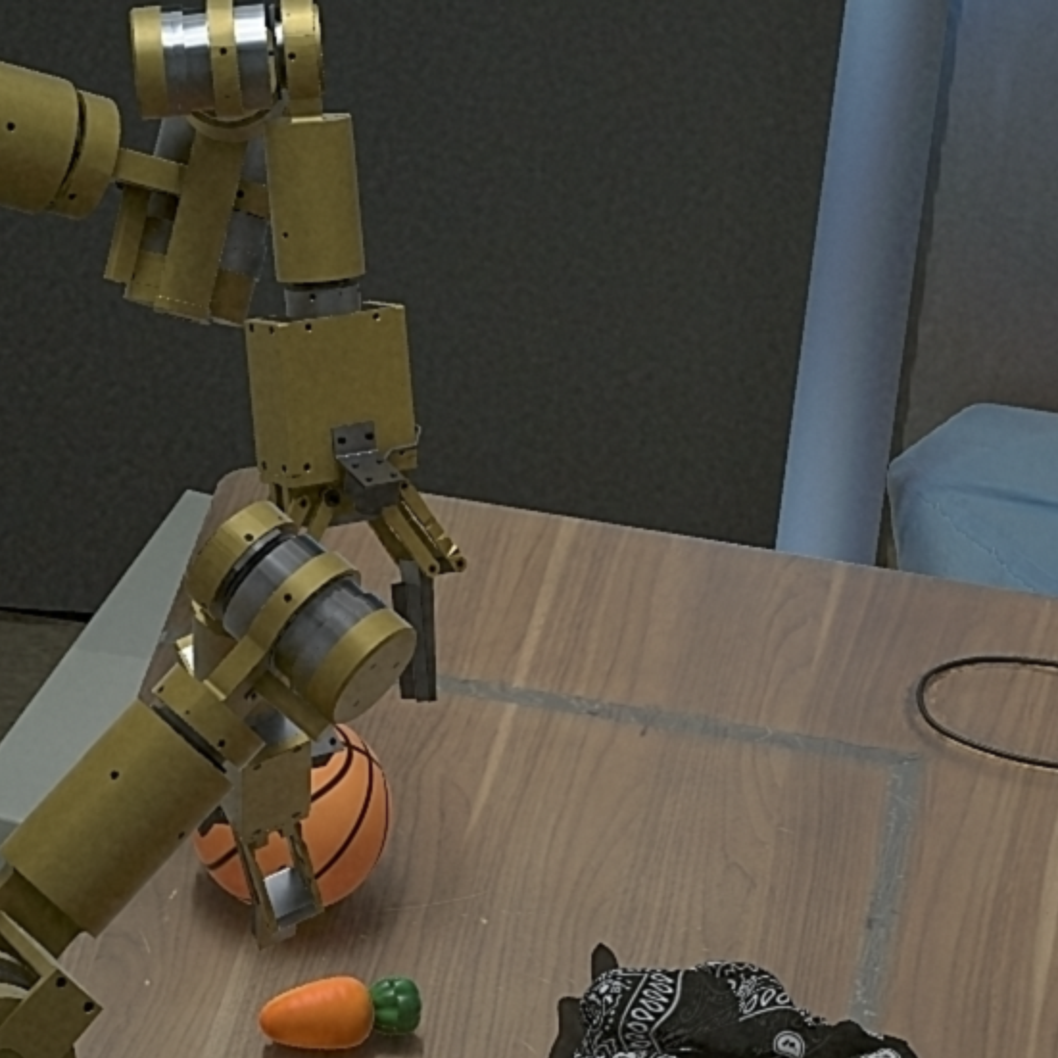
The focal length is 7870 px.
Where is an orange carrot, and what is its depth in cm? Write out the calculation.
Pixel: (294, 1016)
Opposite edges: (259, 1015), (420, 1010)
Apparent size = √((420 - 259)² + (1015 - 1010)²) = 161 px
Physical size ≈ 9.1 cm
Depth = focal length × physical size / apparent size = 7870 × 9.1 / 161 = 444.8 cm
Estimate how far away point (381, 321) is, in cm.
445.4
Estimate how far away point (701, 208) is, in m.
6.126
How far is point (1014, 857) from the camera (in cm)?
468.4
